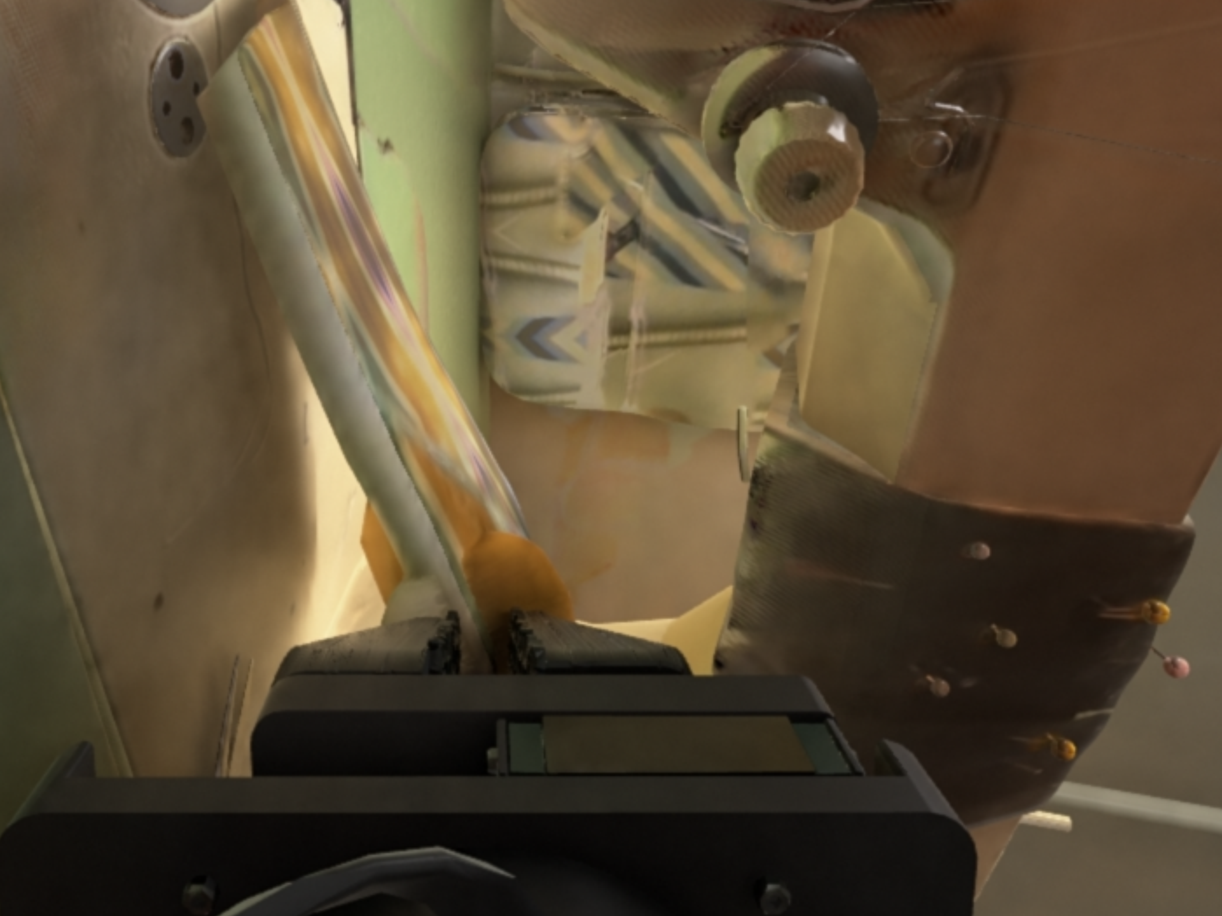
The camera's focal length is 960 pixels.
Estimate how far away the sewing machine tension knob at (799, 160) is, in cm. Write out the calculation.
Physical size ≈ 1.9 cm
Edge pixels: (799, 103), (799, 234)
Size in the image = 234 - 103 = 131 px
Distance from the camera = focal length * physical size / size in the image = 960 * 1.9 / 131 = 13.9 cm
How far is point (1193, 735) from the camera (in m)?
0.684
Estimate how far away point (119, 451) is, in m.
0.195
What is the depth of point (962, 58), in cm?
15.0
